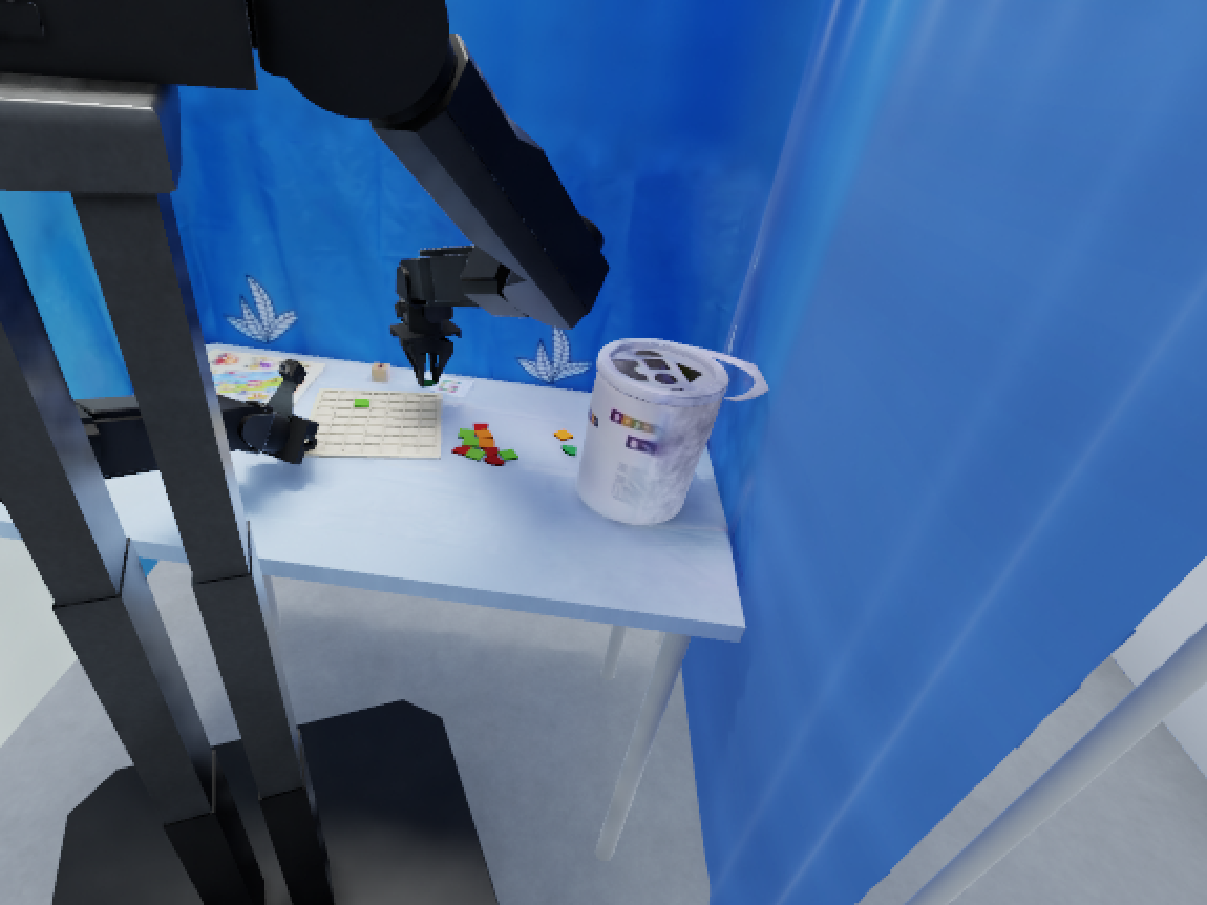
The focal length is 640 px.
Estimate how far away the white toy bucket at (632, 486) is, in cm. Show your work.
Real span ≈ 16.3 cm
Opposite edges: (583, 441), (696, 466)
Span in the image = √((696 - 583)² + (466 - 441)²) = 116 px
Distance = focal length · real span / span in the image = 640 · 16.3 / 116 = 89.9 cm
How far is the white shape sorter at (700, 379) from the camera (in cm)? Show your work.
Real span ≈ 22.6 cm
Opposite edges: (598, 359), (765, 392)
Span in the image = √((765 - 598)² + (392 - 359)²) = 170 px
Distance = focal length · real span / span in the image = 640 · 22.6 / 170 = 85.1 cm
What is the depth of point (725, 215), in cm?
107.0
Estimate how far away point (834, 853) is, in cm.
54.3
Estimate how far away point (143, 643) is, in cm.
53.7
